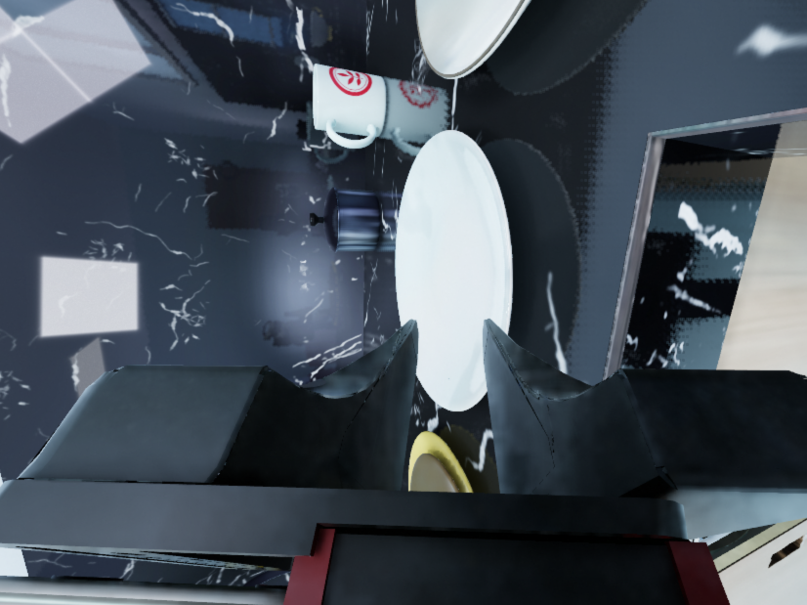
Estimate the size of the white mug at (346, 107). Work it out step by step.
Actual span: about 10.9 cm
Edges: (339, 144), (353, 71)
Apparent span = sqrt((353 - 339)^2 + (144 - 71)^2) = 74 px
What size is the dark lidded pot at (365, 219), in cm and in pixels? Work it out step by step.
Actual span: about 10.3 cm
Edges: (357, 189), (358, 251)
Apparent span = sqrt((358 - 357)^2 + (251 - 189)^2) = 62 px
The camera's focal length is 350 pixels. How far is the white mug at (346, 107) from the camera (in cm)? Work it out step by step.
Depth = focal length * actual span / apparent span = 350 * 10.9 / 74 = 51.6 cm
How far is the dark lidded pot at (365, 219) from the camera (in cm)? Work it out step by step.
Depth = focal length * actual span / apparent span = 350 * 10.3 / 62 = 58.1 cm
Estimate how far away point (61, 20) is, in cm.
48.4
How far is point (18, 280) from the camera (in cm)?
53.0
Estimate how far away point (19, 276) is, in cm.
53.0
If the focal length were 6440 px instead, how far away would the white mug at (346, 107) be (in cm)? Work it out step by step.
Depth = focal length * actual span / apparent span = 6440 * 10.9 / 74 = 948.6 cm
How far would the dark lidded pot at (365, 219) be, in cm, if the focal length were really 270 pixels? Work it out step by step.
Depth = focal length * actual span / apparent span = 270 * 10.3 / 62 = 44.9 cm
